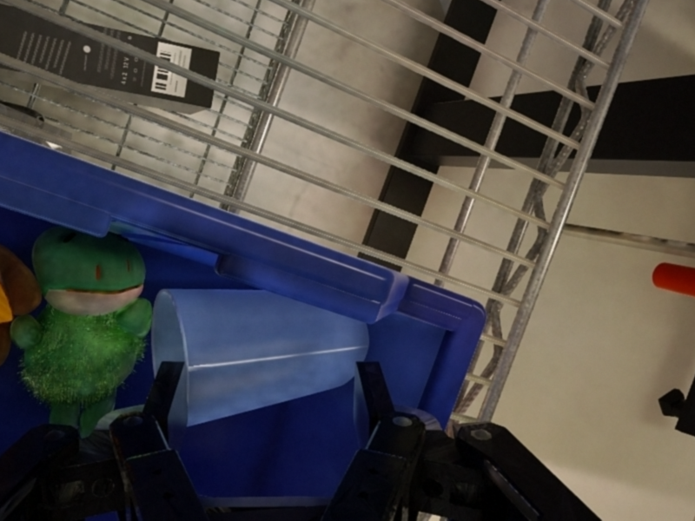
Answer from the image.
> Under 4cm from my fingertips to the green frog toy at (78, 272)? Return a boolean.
false
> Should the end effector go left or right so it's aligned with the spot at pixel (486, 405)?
right
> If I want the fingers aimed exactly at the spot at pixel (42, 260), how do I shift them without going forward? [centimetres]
7.5cm left / 3.9cm up
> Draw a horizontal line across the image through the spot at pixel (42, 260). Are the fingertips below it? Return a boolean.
true
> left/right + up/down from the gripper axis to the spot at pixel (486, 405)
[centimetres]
10.2cm right / 5.4cm down
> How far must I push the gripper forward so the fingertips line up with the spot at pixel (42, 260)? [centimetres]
approximately 1.1cm
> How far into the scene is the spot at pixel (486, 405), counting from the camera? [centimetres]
approximately 31.5cm
